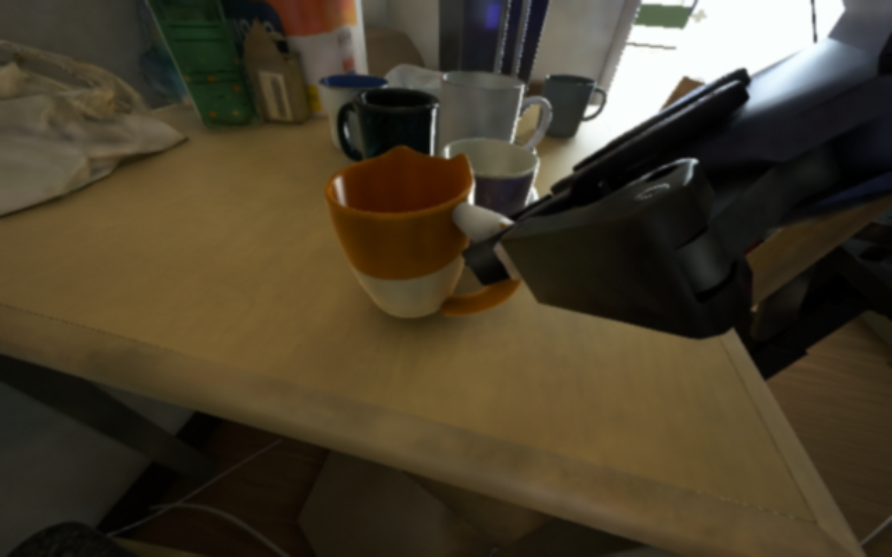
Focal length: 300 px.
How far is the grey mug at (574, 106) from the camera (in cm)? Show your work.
True span ≈ 11.2 cm
Edge pixels: (574, 75), (574, 136)
Apparent span = 136 − 75 = 61 px
Distance from the camera = focal length × true span / apparent span = 300 × 11.2 / 61 = 55.1 cm
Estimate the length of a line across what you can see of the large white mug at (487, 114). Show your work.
True span ≈ 12.7 cm
Edge pixels: (439, 114), (551, 114)
Apparent span = 551 − 439 = 112 px
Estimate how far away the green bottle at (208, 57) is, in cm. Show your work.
True span ≈ 9.0 cm
Edge pixels: (178, 72), (235, 46)
Apparent span = √((235 − 178)² + (72 − 46)²) = 63 px
Distance from the camera = focal length × true span / apparent span = 300 × 9.0 / 63 = 42.9 cm
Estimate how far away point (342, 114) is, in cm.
38.0
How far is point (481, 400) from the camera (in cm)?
18.8
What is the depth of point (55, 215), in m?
0.305
